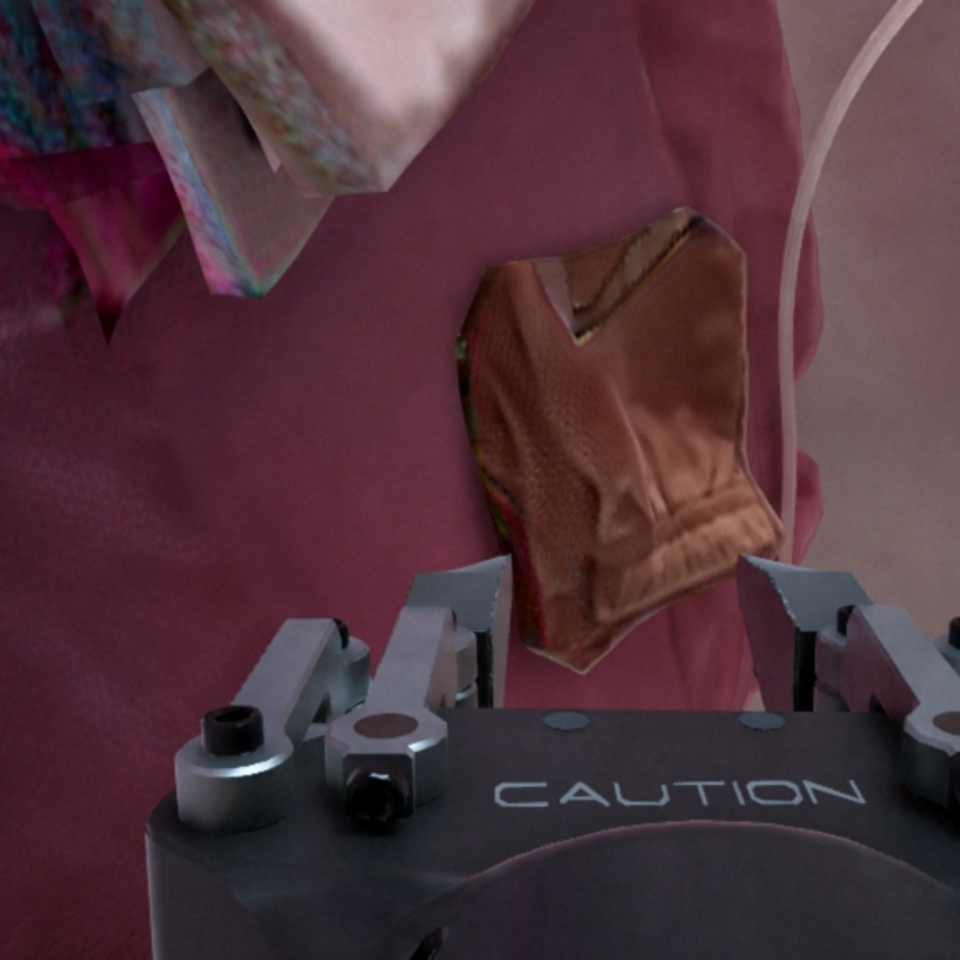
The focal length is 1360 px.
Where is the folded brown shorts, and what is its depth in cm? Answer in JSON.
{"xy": [655, 325], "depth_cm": 46.5}
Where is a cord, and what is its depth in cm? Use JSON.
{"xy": [894, 19], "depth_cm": 43.7}
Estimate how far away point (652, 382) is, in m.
0.467
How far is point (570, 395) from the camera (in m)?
0.399
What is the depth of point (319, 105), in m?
0.157
